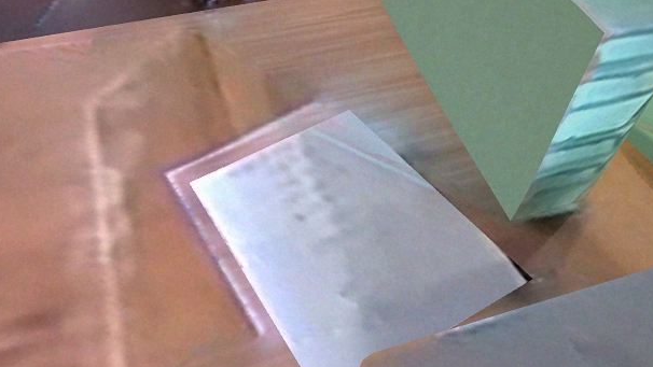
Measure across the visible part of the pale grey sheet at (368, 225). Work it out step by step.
Physical size ≈ 13.8 cm
Endpoints: (256, 294), (433, 187)
Apparent size = √((433 - 256)² + (294 - 187)²) = 207 px
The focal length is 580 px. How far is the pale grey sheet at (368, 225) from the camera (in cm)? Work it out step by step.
Distance = focal length · physical size / apparent size = 580 · 13.8 / 207 = 38.7 cm
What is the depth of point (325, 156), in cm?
40.9
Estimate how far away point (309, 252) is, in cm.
35.6
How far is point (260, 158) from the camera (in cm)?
40.3
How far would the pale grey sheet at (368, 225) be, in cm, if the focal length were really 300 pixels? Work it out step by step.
Distance = focal length · physical size / apparent size = 300 · 13.8 / 207 = 20.0 cm
